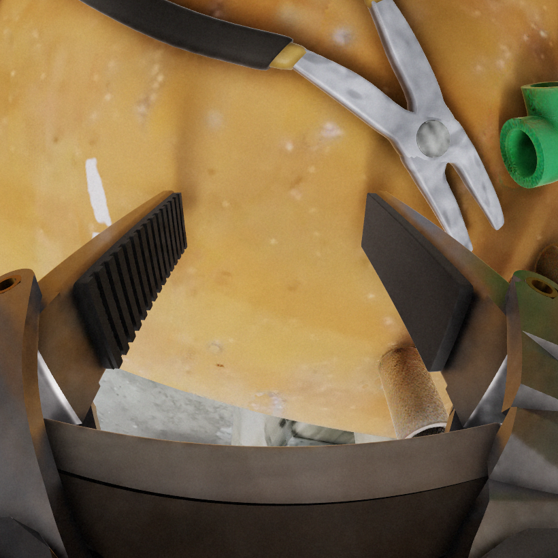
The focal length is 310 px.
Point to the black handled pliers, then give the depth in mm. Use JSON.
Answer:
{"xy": [435, 145], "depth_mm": 91}

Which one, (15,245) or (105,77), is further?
(15,245)

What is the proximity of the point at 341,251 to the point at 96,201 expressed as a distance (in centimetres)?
10.3

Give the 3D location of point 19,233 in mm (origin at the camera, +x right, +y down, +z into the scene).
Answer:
(-127, -24, 116)

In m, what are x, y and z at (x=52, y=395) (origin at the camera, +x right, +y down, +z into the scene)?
(-0.037, 0.019, 0.039)

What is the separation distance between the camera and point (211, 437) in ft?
4.670

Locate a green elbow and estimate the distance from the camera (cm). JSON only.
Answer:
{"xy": [546, 126], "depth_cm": 7.4}

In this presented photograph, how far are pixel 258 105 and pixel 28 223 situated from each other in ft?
0.384

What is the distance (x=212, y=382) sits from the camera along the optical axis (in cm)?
16.1

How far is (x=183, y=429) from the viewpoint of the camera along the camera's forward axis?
1390 millimetres

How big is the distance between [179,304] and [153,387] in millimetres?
1296

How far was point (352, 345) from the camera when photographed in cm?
14.9

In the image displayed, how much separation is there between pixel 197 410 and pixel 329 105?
1.434 metres

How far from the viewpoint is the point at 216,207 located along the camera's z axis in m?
0.115

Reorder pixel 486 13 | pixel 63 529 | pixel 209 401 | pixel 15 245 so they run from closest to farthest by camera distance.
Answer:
pixel 63 529 < pixel 486 13 < pixel 15 245 < pixel 209 401

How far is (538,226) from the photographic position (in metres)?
0.117

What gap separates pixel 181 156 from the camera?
10.5 cm

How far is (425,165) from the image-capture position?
0.096 m

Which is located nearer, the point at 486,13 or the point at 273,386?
the point at 486,13
